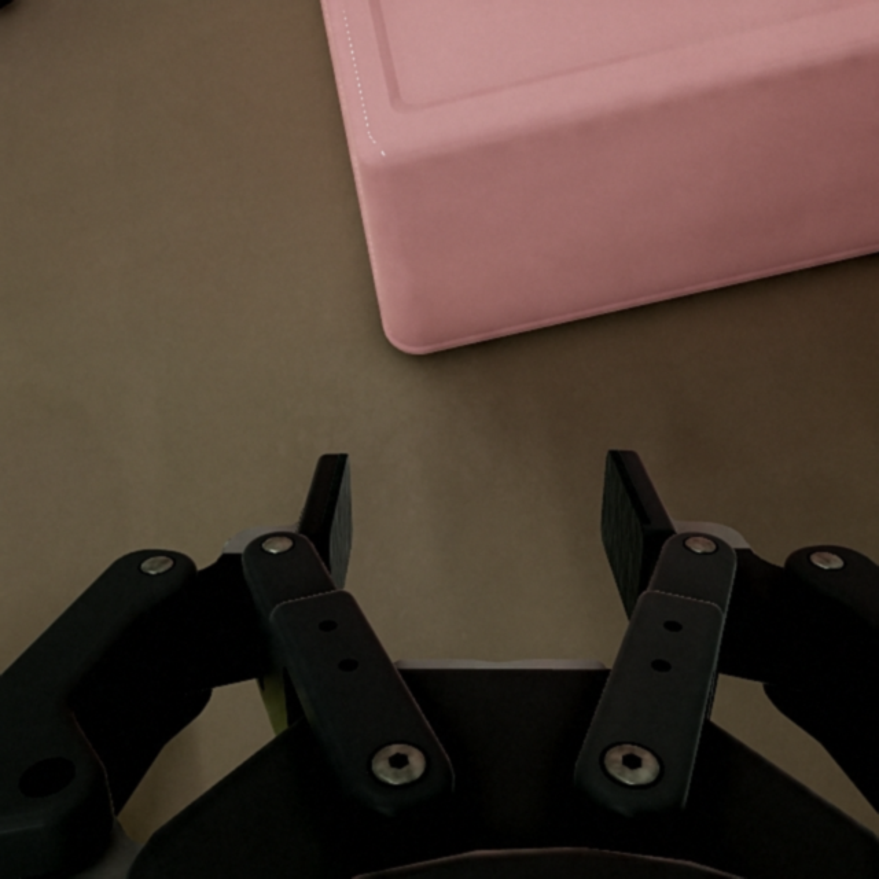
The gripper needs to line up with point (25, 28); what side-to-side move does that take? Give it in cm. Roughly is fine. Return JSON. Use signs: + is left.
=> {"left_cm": 19}
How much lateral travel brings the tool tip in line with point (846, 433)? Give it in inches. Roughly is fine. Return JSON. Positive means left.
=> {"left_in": -5}
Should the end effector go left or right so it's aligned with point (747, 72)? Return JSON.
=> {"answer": "right"}
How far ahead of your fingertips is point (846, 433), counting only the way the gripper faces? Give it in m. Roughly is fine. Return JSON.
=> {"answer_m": 0.09}
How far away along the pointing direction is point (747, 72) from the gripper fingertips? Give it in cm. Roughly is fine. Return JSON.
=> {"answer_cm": 6}
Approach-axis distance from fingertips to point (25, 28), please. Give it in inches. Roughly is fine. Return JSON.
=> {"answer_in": 10}
